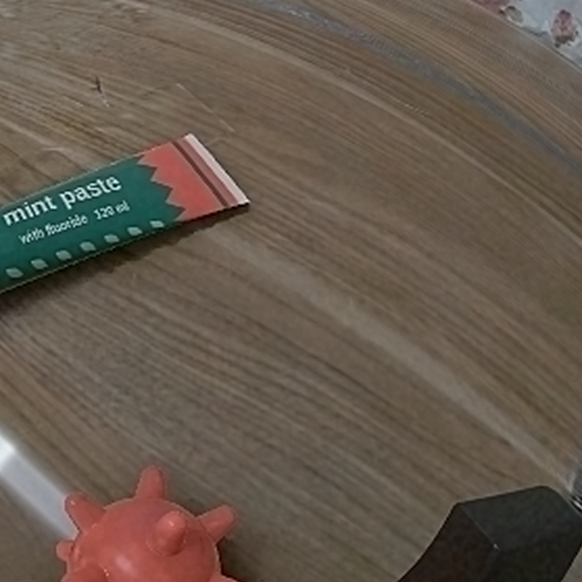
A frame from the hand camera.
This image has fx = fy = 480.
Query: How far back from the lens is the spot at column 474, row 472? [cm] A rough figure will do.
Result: 21
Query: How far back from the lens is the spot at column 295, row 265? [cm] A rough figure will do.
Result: 24
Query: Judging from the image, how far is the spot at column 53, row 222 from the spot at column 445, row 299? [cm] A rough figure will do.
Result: 20
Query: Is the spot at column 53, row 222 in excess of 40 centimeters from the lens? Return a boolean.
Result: false
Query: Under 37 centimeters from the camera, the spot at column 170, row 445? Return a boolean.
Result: true
